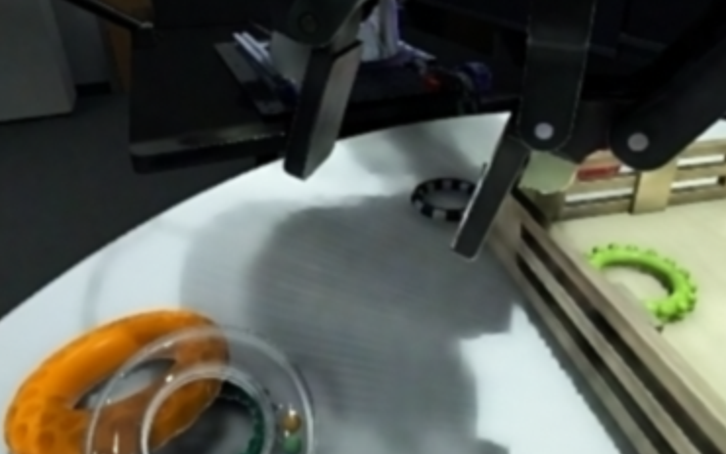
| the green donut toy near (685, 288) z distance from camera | 11.7 inches |
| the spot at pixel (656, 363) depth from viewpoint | 8.1 inches |
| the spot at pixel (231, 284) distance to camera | 13.3 inches |
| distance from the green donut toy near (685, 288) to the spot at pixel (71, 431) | 12.2 inches |
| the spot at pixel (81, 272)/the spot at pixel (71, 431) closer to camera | the spot at pixel (71, 431) |
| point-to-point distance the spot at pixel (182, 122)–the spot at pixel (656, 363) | 23.4 inches |
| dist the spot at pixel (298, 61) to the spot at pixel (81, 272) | 11.1 inches |
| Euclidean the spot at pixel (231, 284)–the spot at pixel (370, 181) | 6.3 inches |
